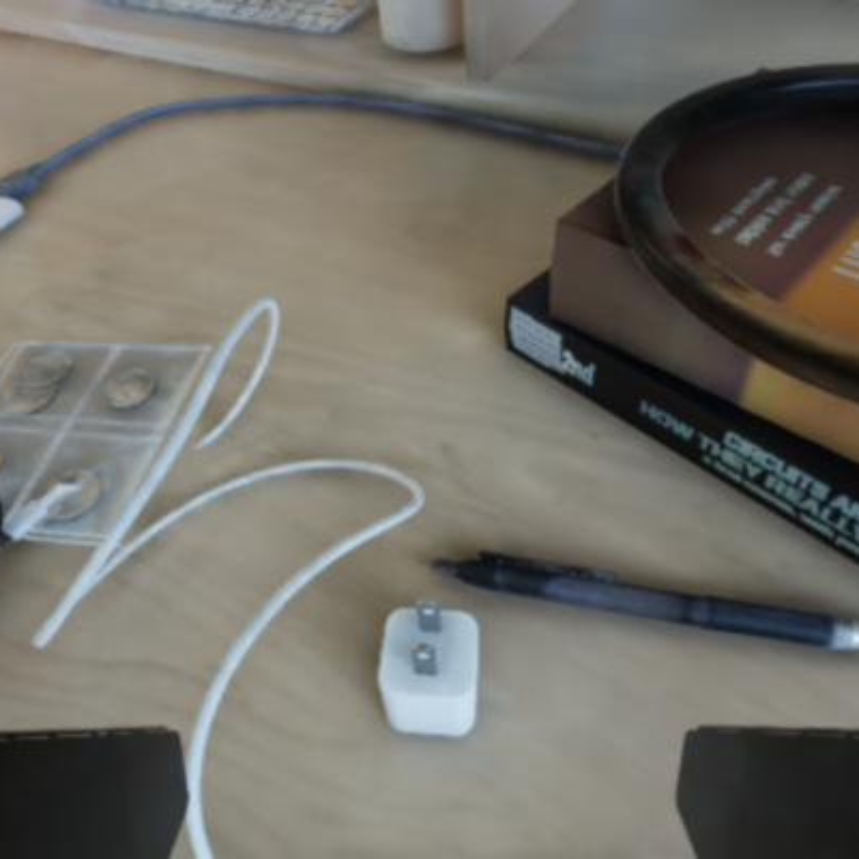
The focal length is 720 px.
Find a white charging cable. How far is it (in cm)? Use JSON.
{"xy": [200, 729], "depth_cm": 14.3}
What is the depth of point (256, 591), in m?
0.249
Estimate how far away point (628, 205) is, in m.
0.238
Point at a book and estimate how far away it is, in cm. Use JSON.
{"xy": [780, 477], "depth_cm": 24.2}
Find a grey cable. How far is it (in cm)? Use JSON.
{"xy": [18, 190], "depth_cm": 44.1}
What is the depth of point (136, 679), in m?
0.231
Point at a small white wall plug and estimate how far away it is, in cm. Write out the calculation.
Pixel: (428, 664)
Edge pixels: (380, 667), (476, 667)
Apparent size = 476 - 380 = 96 px
Physical size ≈ 2.6 cm
Distance from the camera = focal length · physical size / apparent size = 720 · 2.6 / 96 = 19.5 cm
